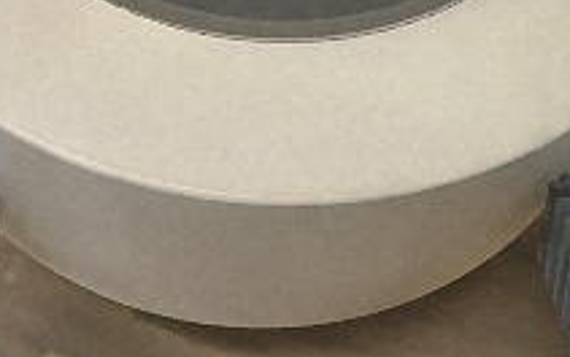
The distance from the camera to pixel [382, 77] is 12.4 cm.
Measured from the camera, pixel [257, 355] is 18.6 cm away.
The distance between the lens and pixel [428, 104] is 12.3 cm.
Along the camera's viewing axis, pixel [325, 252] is 13.3 cm out.
